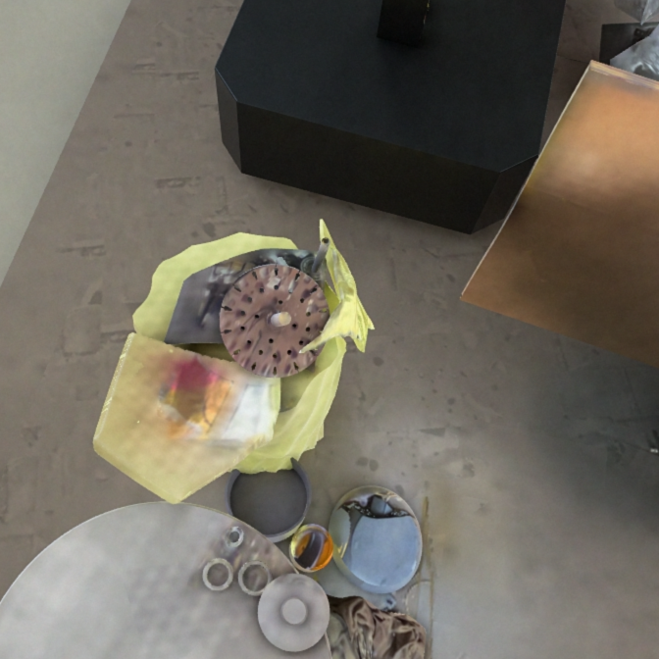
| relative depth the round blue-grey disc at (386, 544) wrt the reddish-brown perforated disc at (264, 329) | 355 millimeters |
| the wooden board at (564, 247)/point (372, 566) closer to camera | the wooden board at (564, 247) |
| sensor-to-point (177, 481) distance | 705 millimeters |
